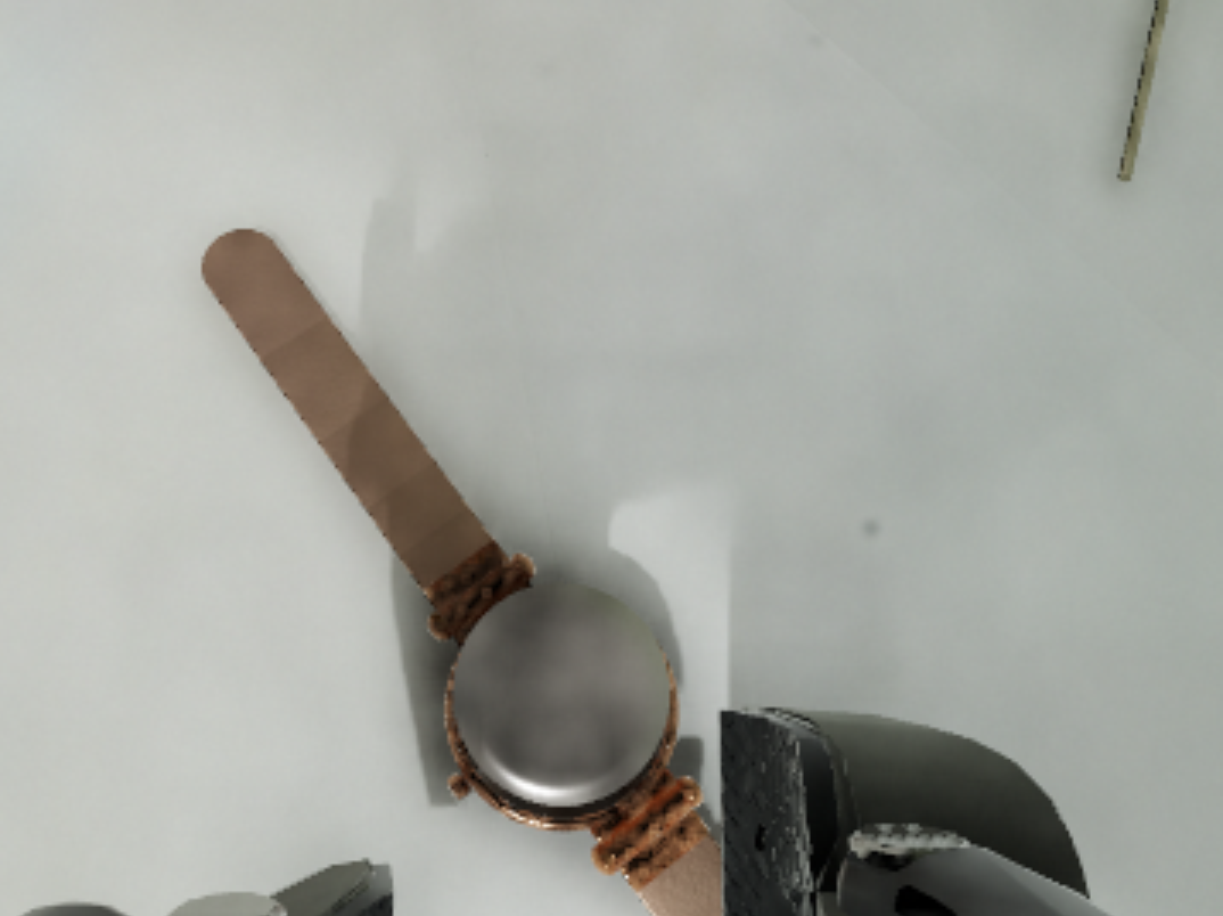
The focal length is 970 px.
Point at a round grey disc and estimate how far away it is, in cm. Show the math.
Position in the image: (592, 671)
Endpoints: (511, 792), (610, 594)
Size in pixels = sqrt((610 - 511)^2 + (792 - 594)^2) = 221 px
Actual size: about 3.0 cm
Depth = focal length * actual size / size in pixels = 970 * 3.0 / 221 = 13.2 cm
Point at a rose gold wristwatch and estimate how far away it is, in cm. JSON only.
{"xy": [380, 452], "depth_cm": 14.9}
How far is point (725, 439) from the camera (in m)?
0.152
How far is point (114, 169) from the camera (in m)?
0.164
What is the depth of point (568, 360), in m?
0.155
